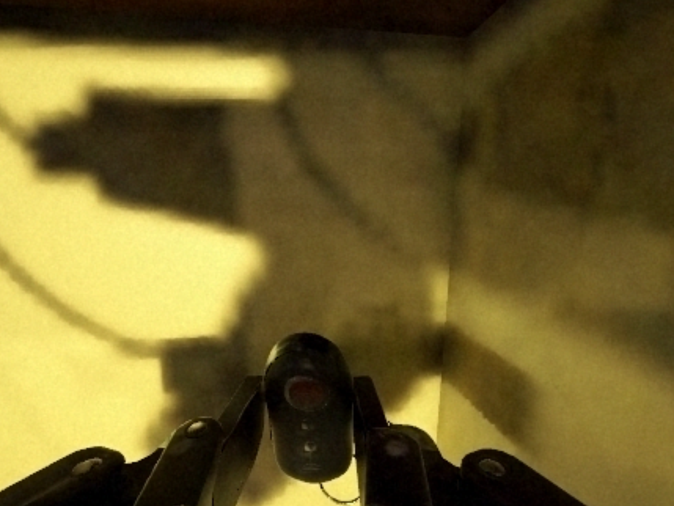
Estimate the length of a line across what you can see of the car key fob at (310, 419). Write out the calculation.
True size ≈ 3.0 cm
Opposite edges: (268, 422), (351, 417)
Size in the image = sqrt((351 - 268)^2 + (422 - 417)^2) = 83 px
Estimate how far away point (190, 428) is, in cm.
7.1
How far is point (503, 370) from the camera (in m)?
0.109
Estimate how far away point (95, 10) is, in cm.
10.6
